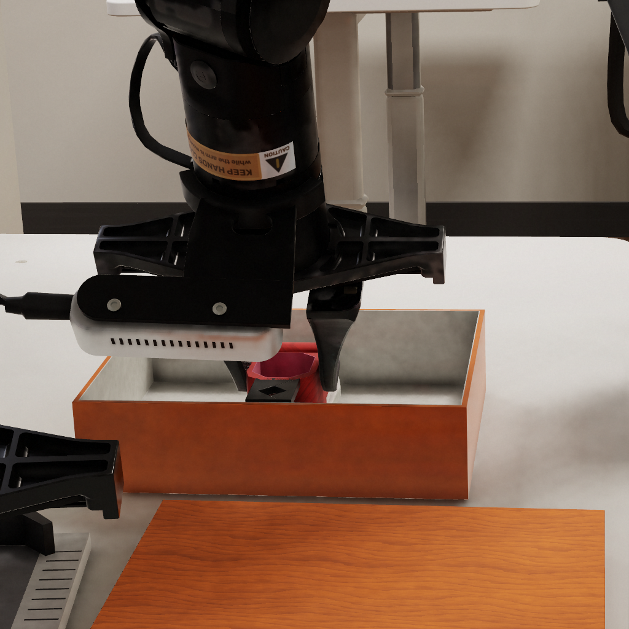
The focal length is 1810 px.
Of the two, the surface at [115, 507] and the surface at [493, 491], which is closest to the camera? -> surface at [115, 507]
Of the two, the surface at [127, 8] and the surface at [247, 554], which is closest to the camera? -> surface at [247, 554]
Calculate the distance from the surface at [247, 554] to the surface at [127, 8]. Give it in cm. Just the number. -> 184.2
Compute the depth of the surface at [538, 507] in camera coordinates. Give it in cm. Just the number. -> 82.9
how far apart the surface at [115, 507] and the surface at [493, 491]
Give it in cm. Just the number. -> 28.0
